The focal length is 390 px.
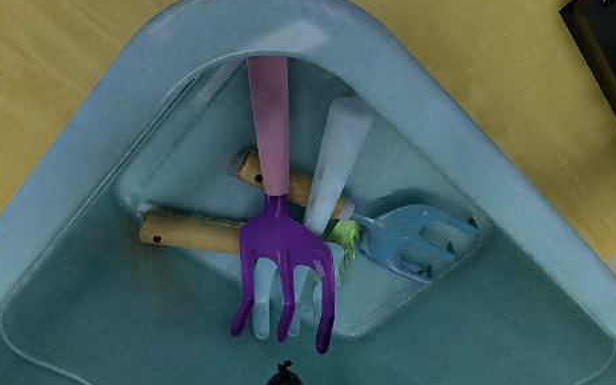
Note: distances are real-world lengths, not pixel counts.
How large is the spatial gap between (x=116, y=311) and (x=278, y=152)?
13.9 centimetres

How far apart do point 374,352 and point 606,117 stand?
0.277 meters

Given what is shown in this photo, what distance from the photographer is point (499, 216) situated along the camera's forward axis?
0.111m

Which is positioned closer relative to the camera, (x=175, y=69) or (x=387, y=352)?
(x=175, y=69)

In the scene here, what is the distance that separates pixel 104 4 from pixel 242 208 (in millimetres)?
163

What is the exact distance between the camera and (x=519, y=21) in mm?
255

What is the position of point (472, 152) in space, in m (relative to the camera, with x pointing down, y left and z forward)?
(-0.010, -0.041, 0.100)

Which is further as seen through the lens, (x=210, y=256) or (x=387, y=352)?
(x=387, y=352)

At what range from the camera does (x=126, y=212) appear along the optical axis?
29.6cm

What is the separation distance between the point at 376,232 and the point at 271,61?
15.2cm

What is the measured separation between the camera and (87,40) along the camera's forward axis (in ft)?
0.767

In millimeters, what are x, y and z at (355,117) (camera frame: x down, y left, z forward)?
(-41, -25, 210)

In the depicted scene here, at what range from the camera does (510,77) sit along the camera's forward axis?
27.6 cm

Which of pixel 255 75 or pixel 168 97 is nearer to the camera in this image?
pixel 168 97

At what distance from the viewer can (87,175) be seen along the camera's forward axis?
0.091m

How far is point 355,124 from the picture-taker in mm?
211

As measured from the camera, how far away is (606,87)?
0.279m
